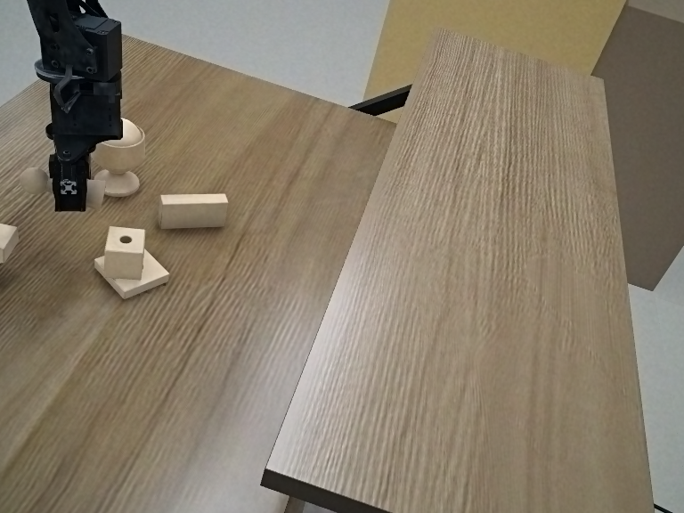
What's the z-distance of the wooden cube at (x=120, y=241) from the camera?
(1) 29 cm (2) 59 cm (3) 121 cm (4) 14 cm
-> (2) 59 cm
Camera distance of the flat square wooden block at (x=151, y=269)?
(1) 89 cm (2) 62 cm (3) 43 cm
-> (2) 62 cm
the depth at the rectangular wooden block at (x=216, y=209)?
(1) 143 cm (2) 68 cm (3) 300 cm
-> (2) 68 cm
